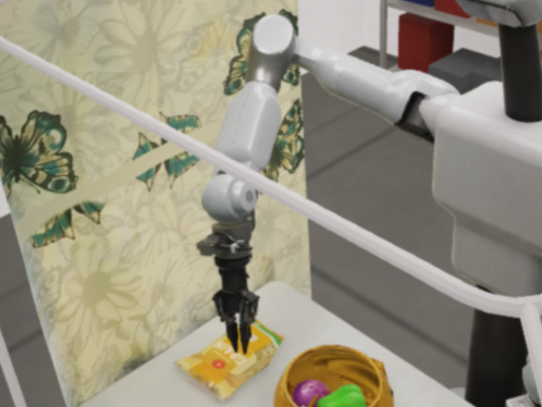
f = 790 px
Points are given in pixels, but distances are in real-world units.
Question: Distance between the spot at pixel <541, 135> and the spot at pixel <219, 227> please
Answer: Approx. 0.60 m

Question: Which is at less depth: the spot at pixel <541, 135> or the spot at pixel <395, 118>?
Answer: The spot at pixel <541, 135>

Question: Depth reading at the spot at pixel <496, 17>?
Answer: Approx. 1.26 m

